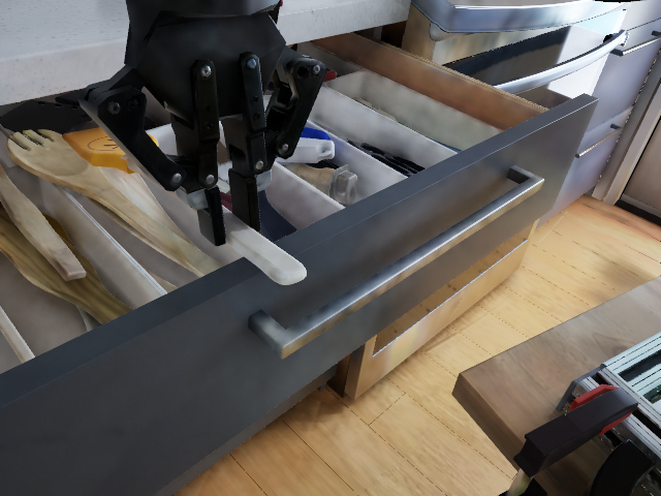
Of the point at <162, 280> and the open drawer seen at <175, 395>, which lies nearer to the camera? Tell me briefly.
The open drawer seen at <175, 395>.
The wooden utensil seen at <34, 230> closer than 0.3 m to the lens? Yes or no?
No.
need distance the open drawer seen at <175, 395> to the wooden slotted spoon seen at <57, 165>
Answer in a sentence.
My estimate is 0.284 m.
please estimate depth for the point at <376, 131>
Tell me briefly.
Depth: 0.695 m.
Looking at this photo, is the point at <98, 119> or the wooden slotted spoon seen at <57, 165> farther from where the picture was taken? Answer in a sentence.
That's the wooden slotted spoon seen at <57, 165>.
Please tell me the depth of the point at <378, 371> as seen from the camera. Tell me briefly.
1.281 m from the camera.
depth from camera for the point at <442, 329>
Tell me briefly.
Close to 1.468 m.
